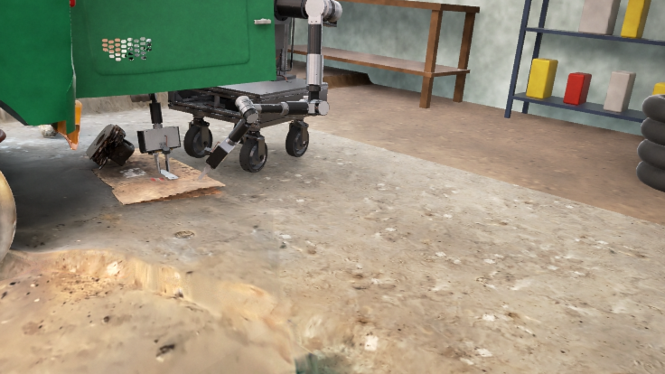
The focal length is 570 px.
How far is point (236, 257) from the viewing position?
170.1cm

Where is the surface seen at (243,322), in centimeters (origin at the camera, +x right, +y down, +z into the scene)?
(-22.8, 34.8, 145.0)

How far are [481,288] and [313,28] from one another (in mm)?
1164

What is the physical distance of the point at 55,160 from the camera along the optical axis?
245.3cm

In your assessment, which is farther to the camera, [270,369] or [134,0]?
[134,0]

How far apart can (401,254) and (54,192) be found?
1.290 m

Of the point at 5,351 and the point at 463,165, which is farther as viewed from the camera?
the point at 463,165

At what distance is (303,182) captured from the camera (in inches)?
96.92

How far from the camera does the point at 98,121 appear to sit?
10.528 ft

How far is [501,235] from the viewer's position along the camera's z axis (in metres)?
2.066

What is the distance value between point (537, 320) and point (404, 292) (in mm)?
362

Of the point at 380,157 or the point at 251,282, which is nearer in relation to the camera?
the point at 251,282

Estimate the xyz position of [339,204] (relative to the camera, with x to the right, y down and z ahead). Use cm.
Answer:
(2.7, 6.9, 223.0)

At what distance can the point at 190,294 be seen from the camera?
154.9 centimetres

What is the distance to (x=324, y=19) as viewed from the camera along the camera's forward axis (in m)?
2.234

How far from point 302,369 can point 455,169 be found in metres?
1.771

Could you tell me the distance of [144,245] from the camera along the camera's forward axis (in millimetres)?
1747
